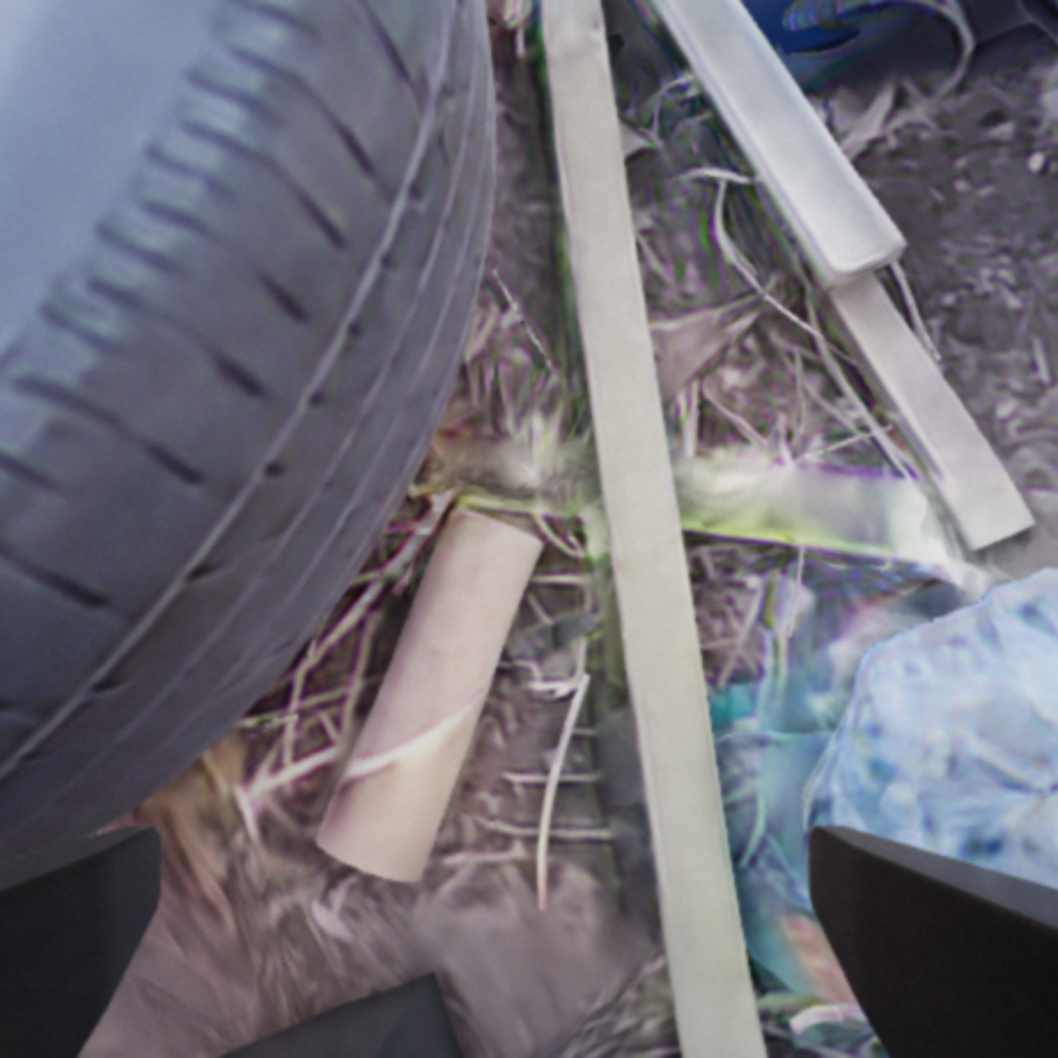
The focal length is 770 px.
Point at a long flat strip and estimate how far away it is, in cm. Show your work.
Pixel: (652, 620)
Edges: (606, 514), (676, 503)
Size in the image = sqrt((676 - 606)**2 + (514 - 503)**2) = 71 px
Real size ~ 2.7 cm
Depth = focal length * real size / size in the image = 770 * 2.7 / 71 = 29.3 cm
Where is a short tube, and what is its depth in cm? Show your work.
Pixel: (437, 666)
Edges: (362, 870), (502, 521)
Size in the image = sqrt((502 - 362)**2 + (870 - 521)**2) = 376 px
Real size ~ 12.8 cm
Depth = focal length * real size / size in the image = 770 * 12.8 / 376 = 26.2 cm
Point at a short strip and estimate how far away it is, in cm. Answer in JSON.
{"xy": [912, 391], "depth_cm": 29.6}
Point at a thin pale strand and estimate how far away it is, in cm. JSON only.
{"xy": [540, 859], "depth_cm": 28.1}
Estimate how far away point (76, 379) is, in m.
0.145
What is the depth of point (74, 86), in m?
0.153
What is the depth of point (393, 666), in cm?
28.3
